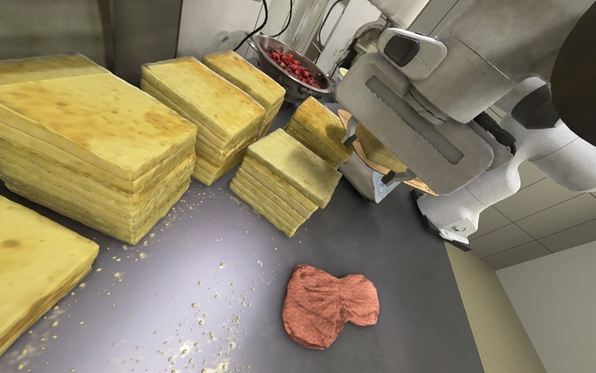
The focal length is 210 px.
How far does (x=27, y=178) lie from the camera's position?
7.83 inches

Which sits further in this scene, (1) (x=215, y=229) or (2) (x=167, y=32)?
(2) (x=167, y=32)

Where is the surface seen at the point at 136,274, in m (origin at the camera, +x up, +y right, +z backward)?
(-0.101, -0.185, -0.237)

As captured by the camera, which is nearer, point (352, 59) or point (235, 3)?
point (235, 3)

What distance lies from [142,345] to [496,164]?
416mm

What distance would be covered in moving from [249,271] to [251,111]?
248 millimetres

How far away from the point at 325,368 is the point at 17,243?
1.157ft

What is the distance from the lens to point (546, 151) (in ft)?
1.60

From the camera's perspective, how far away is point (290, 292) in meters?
0.31

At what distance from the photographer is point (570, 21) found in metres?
0.14

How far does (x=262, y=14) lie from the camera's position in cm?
69.4

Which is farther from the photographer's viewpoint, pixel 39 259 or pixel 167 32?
pixel 167 32

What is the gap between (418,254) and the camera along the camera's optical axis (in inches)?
21.87

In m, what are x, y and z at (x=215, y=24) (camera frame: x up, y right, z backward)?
(0.422, -0.214, -0.538)

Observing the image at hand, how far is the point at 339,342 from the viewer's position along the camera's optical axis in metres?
0.31

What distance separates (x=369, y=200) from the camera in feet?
1.81

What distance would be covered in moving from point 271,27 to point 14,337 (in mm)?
1398
